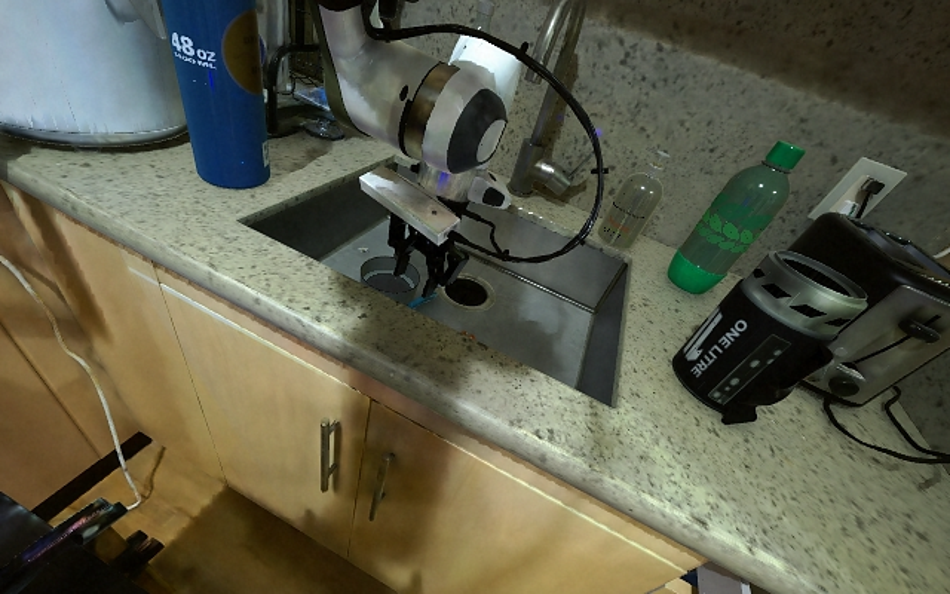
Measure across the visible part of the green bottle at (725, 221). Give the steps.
True size ≈ 8.4 cm
Opposite edges: (709, 208), (752, 243)
Size in pixels = √((752 − 709)² + (243 − 208)²) = 55 px
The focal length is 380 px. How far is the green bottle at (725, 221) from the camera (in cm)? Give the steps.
Depth = focal length × true size ÷ size in pixels = 380 × 8.4 ÷ 55 = 58.0 cm
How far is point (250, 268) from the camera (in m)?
0.43
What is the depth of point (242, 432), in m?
0.70
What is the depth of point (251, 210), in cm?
51.4
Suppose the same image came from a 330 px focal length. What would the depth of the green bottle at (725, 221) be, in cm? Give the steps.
Depth = focal length × true size ÷ size in pixels = 330 × 8.4 ÷ 55 = 50.4 cm
